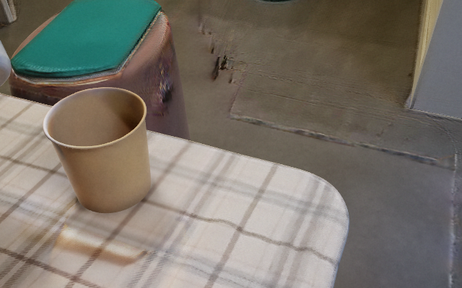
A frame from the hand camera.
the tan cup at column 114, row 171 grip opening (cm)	8
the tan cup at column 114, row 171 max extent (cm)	12
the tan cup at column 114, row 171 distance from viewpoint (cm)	37
